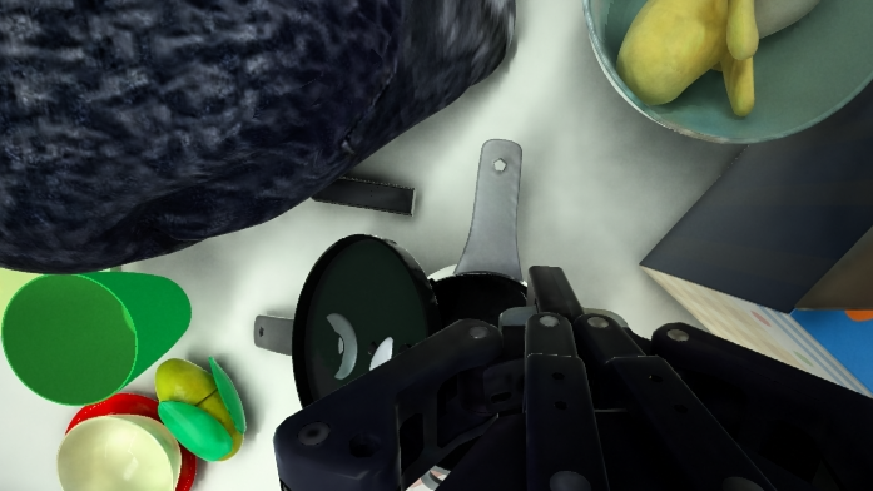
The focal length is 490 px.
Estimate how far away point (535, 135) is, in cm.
33.5
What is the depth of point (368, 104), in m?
0.23
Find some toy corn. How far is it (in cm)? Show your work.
Position in the image: (196, 406)
Edges: (195, 364), (207, 460)
Apparent size = √((207 - 195)² + (460 - 364)²) = 97 px
Actual size ≈ 6.5 cm
Depth = focal length × actual size / apparent size = 490 × 6.5 / 97 = 32.8 cm
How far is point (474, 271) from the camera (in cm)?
27.2
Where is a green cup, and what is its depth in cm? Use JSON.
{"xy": [139, 323], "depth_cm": 27.8}
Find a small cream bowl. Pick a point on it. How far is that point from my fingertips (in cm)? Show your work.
Where the fingertips would meet: at (543, 291), depth ≈ 17.1 cm
Small cream bowl: at (104, 452), depth ≈ 35.5 cm
Ahead = object depth - fingertip depth = 35.5 - 17.1 = 18.4 cm
Right of the fingertips ≈ -28.4 cm
Down from the fingertips ≈ 12.4 cm
Distance = √(ahead² + right² + down²) = √(18.4² + (-28.4)² + 12.4²) = 36.0 cm
